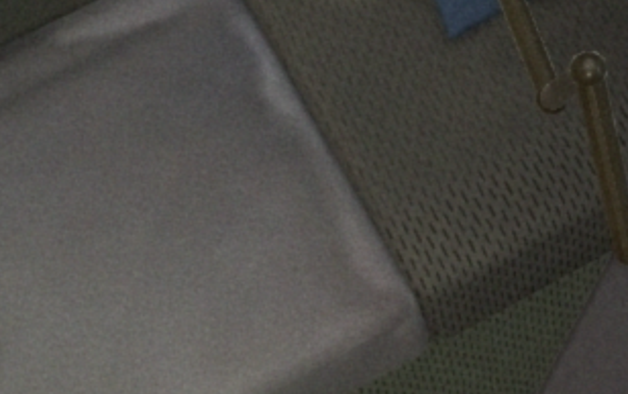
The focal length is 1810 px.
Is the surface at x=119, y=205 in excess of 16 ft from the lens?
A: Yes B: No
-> B
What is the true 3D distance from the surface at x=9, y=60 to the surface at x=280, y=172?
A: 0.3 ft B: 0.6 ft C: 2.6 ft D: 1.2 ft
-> D
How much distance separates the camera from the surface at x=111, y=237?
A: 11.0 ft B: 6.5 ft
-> B
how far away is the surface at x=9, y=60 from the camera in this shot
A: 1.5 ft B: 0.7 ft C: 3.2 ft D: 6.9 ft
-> D
